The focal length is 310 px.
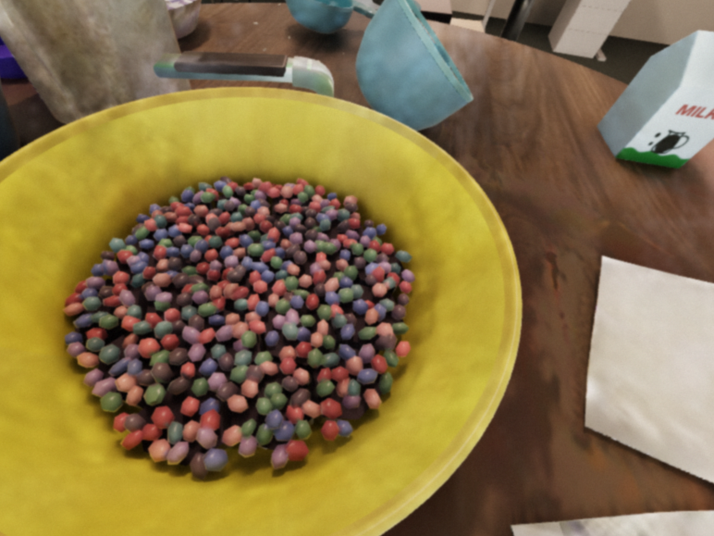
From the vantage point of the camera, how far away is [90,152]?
0.12 meters

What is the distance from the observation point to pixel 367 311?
0.386 ft

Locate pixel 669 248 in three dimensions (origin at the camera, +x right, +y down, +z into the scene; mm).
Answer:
(193, -11, 218)

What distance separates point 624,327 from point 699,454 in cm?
5.6

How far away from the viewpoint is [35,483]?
5.9 centimetres

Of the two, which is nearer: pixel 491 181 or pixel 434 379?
pixel 434 379

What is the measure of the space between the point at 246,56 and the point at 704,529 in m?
0.29

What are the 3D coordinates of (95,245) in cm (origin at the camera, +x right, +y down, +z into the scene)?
(-11.2, -0.9, 12.2)

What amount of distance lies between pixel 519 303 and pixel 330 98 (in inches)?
4.75

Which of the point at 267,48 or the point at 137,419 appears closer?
the point at 137,419

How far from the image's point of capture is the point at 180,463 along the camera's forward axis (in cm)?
8.4

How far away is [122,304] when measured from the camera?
0.362 ft

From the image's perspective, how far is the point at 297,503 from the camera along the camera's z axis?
69 millimetres

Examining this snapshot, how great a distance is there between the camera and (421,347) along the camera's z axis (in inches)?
4.55

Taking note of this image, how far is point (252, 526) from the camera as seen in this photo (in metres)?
0.06

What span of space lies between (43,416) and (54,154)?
0.10 metres

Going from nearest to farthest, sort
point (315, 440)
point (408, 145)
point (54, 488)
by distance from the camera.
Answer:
point (54, 488) < point (315, 440) < point (408, 145)
